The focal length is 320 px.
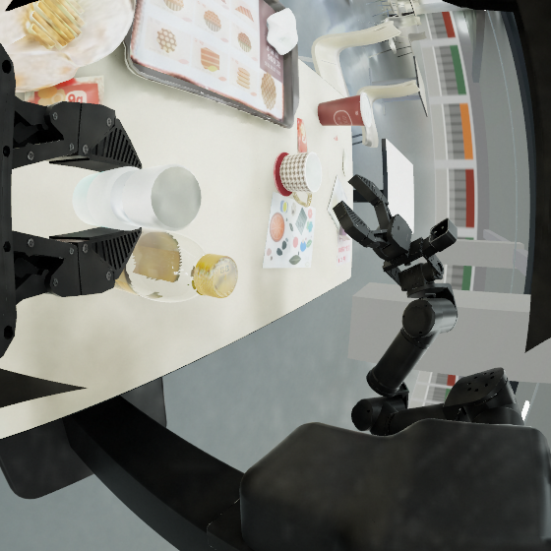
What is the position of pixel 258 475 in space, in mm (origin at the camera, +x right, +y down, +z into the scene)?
(-14, 228, 322)

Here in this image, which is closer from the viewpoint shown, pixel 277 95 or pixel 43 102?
pixel 43 102

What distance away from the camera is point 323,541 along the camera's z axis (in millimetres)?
257

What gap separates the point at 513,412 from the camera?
369 mm

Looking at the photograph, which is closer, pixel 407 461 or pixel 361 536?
pixel 361 536

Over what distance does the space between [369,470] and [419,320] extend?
1.133 feet

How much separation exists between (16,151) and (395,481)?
377 millimetres

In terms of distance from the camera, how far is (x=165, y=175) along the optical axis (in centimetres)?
12.7

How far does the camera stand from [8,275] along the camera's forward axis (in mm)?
63

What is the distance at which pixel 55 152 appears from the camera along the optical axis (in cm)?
9.4

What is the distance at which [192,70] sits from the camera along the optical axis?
1.239ft

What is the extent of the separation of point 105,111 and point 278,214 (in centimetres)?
51.0

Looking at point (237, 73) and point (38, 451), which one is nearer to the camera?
point (237, 73)

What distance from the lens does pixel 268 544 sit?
30.1cm

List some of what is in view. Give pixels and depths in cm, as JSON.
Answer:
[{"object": "colourful printed sheet", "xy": [298, 247], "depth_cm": 71.8}, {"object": "red paper cup", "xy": [349, 106], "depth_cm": 68.6}]

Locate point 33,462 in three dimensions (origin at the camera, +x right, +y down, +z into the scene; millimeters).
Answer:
(-601, 515, 581)

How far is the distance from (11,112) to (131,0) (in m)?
0.29

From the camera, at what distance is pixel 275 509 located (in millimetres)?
289
